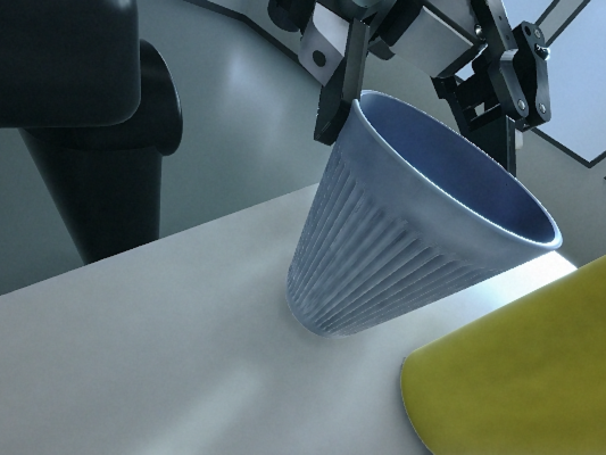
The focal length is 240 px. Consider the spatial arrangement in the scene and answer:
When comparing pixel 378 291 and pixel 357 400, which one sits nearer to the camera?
pixel 378 291

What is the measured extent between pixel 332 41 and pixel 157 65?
0.832ft

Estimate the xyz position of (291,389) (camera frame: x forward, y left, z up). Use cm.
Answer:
(12.8, 0.4, -8.5)

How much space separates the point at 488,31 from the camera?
0.102 metres

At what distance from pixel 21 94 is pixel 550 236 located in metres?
0.285

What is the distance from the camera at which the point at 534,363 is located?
0.285ft

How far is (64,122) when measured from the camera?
0.198m

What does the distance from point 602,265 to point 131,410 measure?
0.192m

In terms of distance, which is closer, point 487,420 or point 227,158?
point 487,420

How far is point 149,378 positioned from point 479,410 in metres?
0.148

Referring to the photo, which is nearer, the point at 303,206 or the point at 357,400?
the point at 357,400

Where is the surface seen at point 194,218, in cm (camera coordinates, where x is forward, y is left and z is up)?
(111.6, 46.2, 3.8)

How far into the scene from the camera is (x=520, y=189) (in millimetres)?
92

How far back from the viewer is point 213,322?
13.6 cm

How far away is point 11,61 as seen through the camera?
0.157 meters

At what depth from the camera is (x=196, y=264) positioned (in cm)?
15.5

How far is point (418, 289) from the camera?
0.078 meters

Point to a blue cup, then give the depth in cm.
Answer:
[399,187], 5.8 cm
